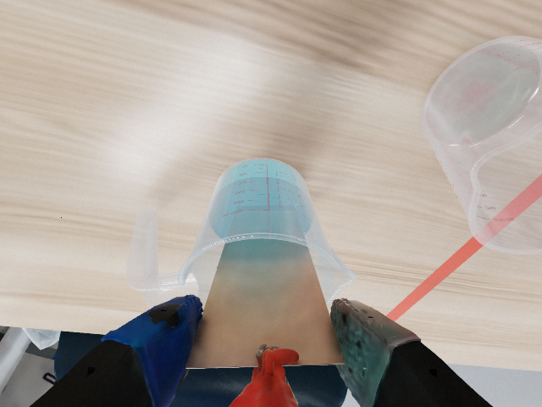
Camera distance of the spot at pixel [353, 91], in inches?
7.2

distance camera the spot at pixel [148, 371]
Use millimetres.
73

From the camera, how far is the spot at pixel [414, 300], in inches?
14.1

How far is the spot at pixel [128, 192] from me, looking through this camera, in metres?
0.233

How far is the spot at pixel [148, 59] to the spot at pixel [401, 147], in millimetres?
174

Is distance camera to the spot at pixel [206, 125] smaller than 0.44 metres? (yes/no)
Yes.

